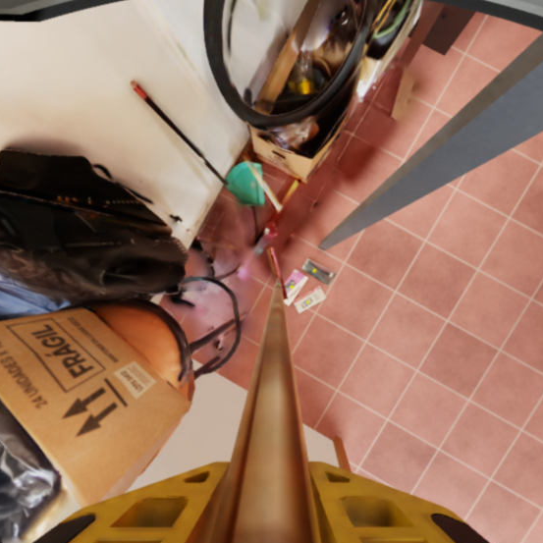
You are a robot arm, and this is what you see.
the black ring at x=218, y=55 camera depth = 720 mm
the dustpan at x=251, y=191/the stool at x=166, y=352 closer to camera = the stool
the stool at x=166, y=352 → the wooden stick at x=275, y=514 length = 617 mm
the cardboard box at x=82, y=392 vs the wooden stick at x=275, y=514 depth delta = 337 mm
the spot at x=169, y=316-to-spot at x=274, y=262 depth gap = 610 mm
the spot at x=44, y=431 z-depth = 321 mm
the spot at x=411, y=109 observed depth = 1269 mm
